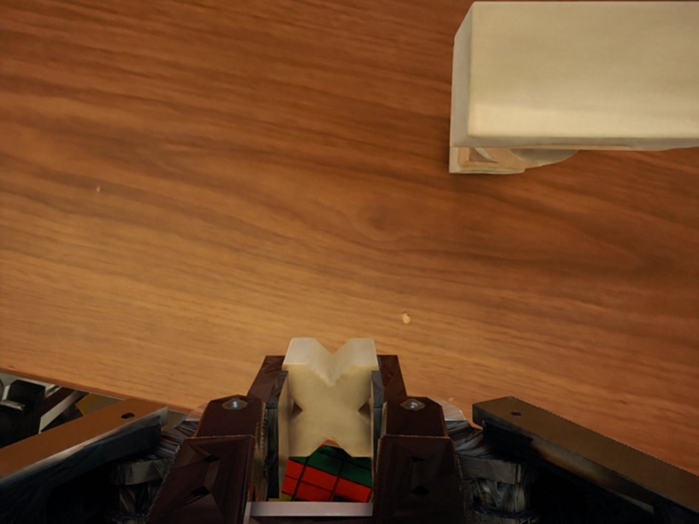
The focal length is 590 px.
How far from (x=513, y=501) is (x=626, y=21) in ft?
0.325

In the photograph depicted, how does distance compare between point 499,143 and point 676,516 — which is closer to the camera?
point 676,516

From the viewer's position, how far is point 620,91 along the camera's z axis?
0.126 metres

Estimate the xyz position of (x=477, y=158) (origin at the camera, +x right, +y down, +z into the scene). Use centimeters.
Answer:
(4.9, -4.0, 23.0)

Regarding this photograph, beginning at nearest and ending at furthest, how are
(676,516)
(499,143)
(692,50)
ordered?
(676,516), (692,50), (499,143)

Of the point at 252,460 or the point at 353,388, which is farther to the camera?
the point at 353,388

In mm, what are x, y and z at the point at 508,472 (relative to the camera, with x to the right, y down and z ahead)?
(28, 37, 104)

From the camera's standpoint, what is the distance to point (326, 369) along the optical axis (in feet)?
0.499

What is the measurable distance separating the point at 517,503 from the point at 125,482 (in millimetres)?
70

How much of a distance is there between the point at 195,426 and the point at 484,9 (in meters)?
0.105

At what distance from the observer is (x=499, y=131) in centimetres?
12.8

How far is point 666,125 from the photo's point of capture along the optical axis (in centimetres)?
12.6

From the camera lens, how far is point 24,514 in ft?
0.290

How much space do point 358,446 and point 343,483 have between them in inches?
38.99

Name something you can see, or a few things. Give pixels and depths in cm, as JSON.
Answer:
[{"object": "wooden arch block", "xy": [576, 55], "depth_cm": 12.5}, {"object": "x-shaped block", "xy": [324, 392], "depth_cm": 14.5}]

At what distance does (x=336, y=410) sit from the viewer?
0.477 ft

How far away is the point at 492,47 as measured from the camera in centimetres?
12.6

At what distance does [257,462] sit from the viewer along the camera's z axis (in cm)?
9.4
